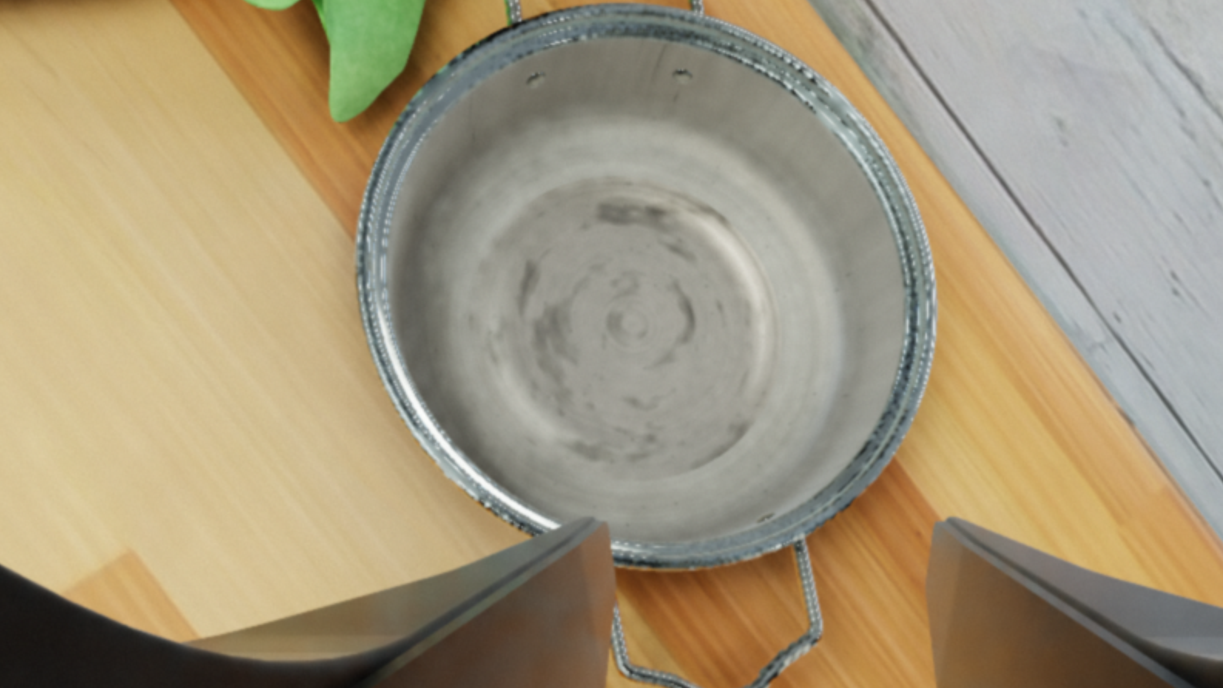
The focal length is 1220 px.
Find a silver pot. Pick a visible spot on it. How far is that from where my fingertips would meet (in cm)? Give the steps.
Where the fingertips would meet: pixel (771, 549), depth ≈ 13.1 cm
Silver pot: pixel (563, 249), depth ≈ 23.0 cm
Forward = object depth − fingertip depth = 23.0 − 13.1 = 9.9 cm
Right of the fingertips ≈ -3.9 cm
Down from the fingertips ≈ -4.7 cm
Straight-line distance = √(forward² + right² + down²) = √(9.9² + (-3.9)² + (-4.7)²) = 11.6 cm
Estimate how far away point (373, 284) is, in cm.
19.1
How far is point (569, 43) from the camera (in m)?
0.21
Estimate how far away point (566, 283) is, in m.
0.23
